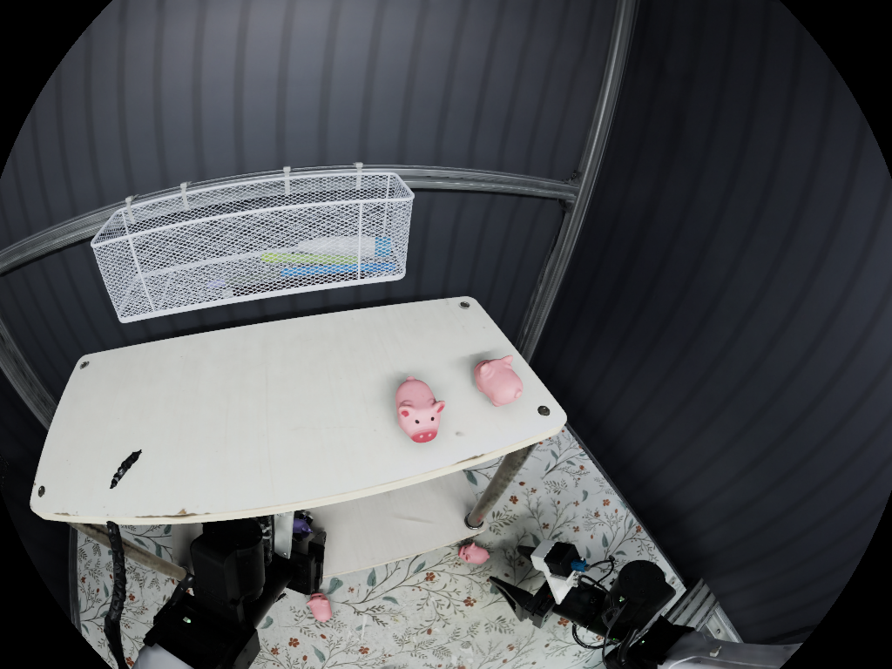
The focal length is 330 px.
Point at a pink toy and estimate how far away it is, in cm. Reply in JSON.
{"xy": [510, 388], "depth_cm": 24.7}
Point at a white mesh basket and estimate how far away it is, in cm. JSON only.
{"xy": [239, 298], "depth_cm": 31.5}
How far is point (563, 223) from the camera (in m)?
0.609
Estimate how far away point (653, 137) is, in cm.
40.3
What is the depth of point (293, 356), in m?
0.271
